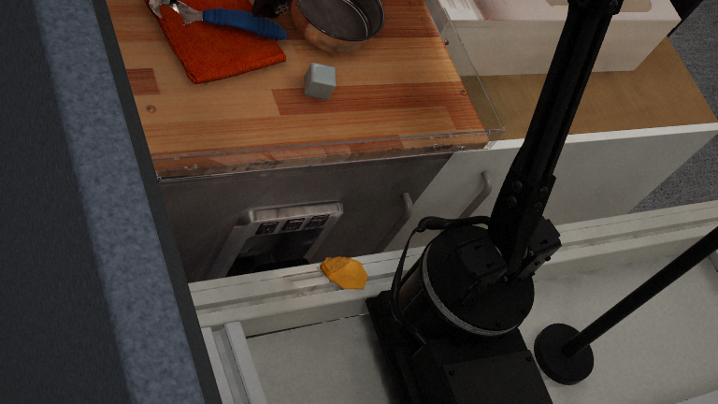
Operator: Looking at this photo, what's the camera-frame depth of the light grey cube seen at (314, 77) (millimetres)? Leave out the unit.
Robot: 919
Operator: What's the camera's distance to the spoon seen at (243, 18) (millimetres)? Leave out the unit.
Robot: 928
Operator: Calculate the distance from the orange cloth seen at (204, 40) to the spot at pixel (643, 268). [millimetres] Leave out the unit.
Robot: 521
